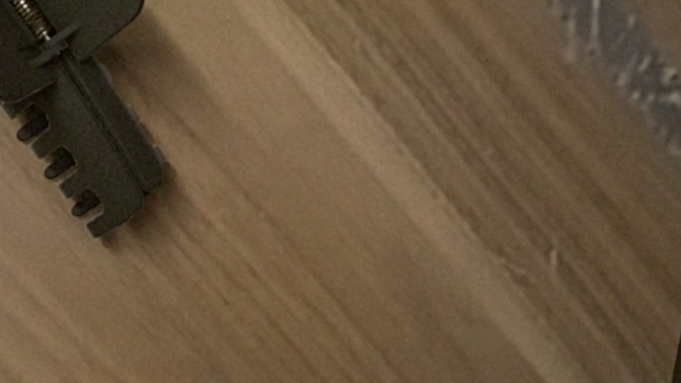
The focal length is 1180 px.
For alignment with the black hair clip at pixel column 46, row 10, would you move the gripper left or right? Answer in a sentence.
To grasp the black hair clip at pixel column 46, row 10, the jaws have to slide left.
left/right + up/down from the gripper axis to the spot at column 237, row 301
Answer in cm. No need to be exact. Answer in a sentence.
The in-plane displacement from the gripper axis to the spot at column 237, row 301 amounts to 2 centimeters to the right and 9 centimeters down.
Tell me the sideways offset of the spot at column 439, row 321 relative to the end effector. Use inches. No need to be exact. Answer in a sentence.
The left/right displacement of the spot at column 439, row 321 relative to the tool tip is 3 inches to the right.
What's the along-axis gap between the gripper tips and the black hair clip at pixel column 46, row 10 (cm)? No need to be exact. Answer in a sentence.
Measured along the approach axis, the fingertips are short of the black hair clip at pixel column 46, row 10 by 17 centimeters.
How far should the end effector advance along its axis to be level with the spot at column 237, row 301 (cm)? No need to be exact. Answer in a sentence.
Projected onto the approach axis, the distance from the fingertips to the spot at column 237, row 301 comes to 19 centimeters.
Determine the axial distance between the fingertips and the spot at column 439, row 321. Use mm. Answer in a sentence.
Looking down the gripper's axis, the fingertips are behind the spot at column 439, row 321 by 199 millimeters.
